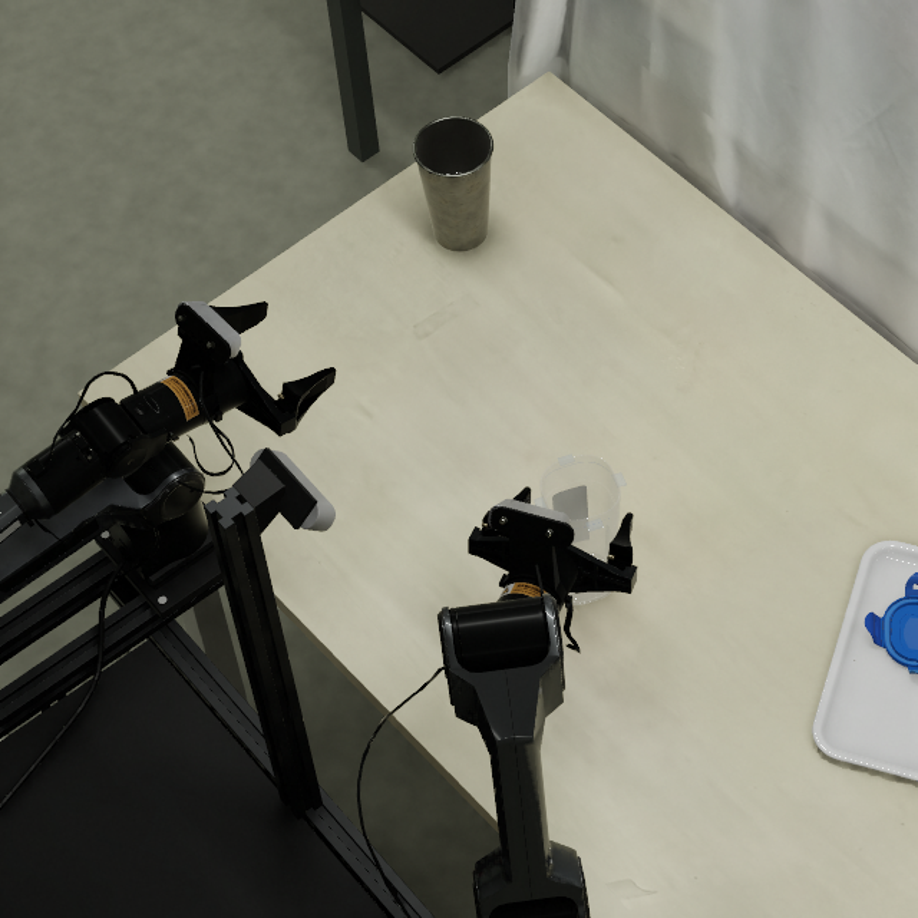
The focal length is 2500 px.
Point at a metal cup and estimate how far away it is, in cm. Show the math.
Location: (451, 142)
Edges: (453, 116), (453, 251)
Size in the image = 251 − 116 = 135 px
Real size ≈ 15.6 cm
Depth = focal length × real size / size in the image = 2500 × 15.6 / 135 = 288.9 cm
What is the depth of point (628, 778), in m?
2.42
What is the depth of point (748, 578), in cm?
254.4
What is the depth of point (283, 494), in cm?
202.8
